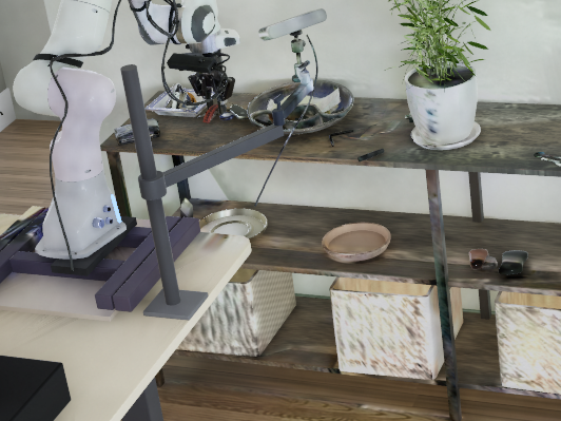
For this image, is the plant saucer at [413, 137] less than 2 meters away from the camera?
No
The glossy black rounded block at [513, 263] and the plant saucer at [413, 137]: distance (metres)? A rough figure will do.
0.4 meters
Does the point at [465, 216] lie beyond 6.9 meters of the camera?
No
